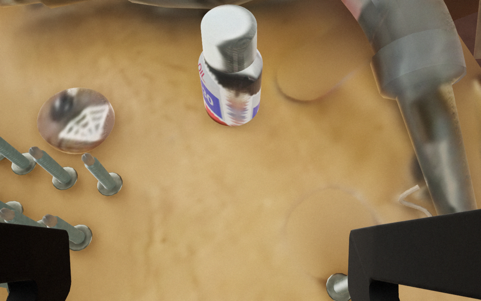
Operator: What left-right and up-down translation of the end effector aligns it with the spot at (406, 25), leaving depth alone?
1: 0.10m to the right, 0.08m down 2: 0.10m to the left, 0.08m down 3: 0.10m to the left, 0.08m up 4: 0.10m to the right, 0.08m up
Robot: 4
Operator: How far do the arm's fingertips sit from the screw at (64, 181)?
1: 0.15m 2: 0.10m
Robot: 1
Operator: Across and up/down, how far is the grey drill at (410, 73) from where the TCP is pointing?
1: 0.10m to the right, 0.05m up 2: 0.10m to the right, 0.05m down 3: 0.10m to the left, 0.05m down 4: 0.10m to the left, 0.05m up
Robot: 1
Operator: How far should the end effector advance along its axis to be level with the grey drill?
1: 0.12m 2: 0.06m
Robot: 1
Operator: Is the spot at (439, 186) leftwards compared to the claw?
1: No 2: Yes
Robot: 1
Operator: According to the camera on the gripper, do we move up or down to point at the spot at (379, 52)?
1: down 2: up
Robot: 2
Operator: how much to nudge the hand left or right for the spot at (379, 52)
1: 0.09m to the right 2: 0.09m to the left
Robot: 1
